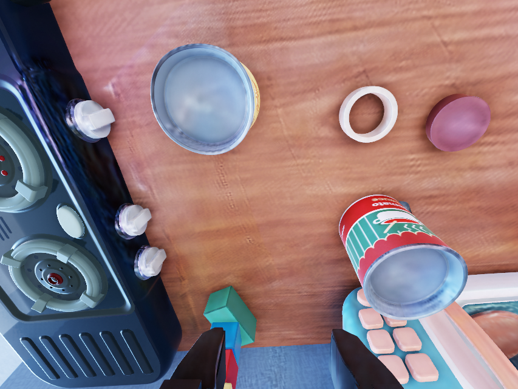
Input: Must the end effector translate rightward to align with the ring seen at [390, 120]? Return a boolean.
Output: True
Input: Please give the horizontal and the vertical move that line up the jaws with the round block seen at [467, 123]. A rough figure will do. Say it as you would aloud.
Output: Right fifteen centimetres, up fourteen centimetres
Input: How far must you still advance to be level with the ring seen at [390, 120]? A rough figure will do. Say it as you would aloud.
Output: Six centimetres
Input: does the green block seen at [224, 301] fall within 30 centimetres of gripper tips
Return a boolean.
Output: True
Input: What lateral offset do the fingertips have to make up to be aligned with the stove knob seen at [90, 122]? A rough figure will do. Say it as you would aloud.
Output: Left fourteen centimetres
